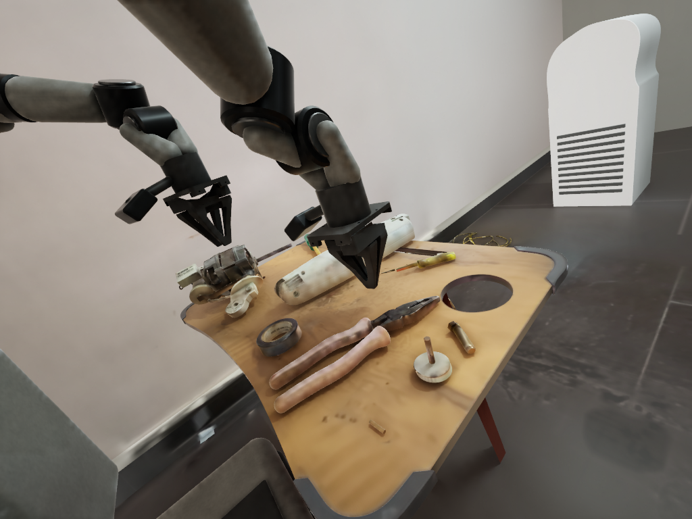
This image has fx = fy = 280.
| depth of the small yellow screwdriver at (447,257) | 43.1 centimetres |
| nearest pick (the white plastic housing at (303,280), the grey motor at (232,274)) | the white plastic housing |
| more remote of the pink handled pliers at (342,364) and the black insulation tape roll at (265,344) | the black insulation tape roll |
| the white disc at (430,363) distance from viewpoint | 25.9 centimetres |
| the spot at (541,401) depth value | 71.3 centimetres |
| dist the small yellow screwdriver at (447,257) to the white plastic housing at (303,280) | 22.4 centimetres |
